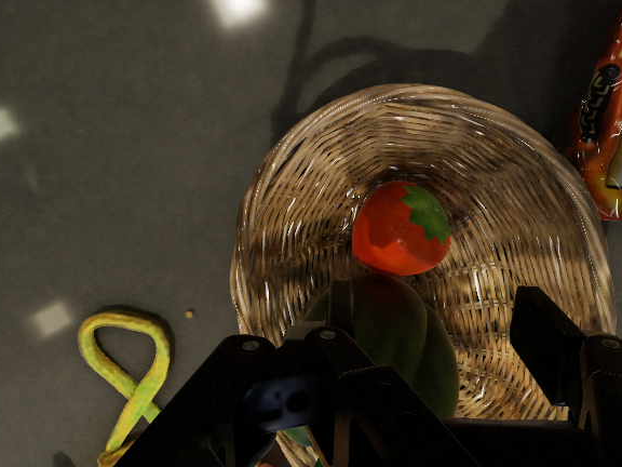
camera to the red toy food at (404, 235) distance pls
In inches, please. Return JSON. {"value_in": 8.1}
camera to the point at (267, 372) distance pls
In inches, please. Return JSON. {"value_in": 4.3}
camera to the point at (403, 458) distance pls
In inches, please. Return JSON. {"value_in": 2.9}
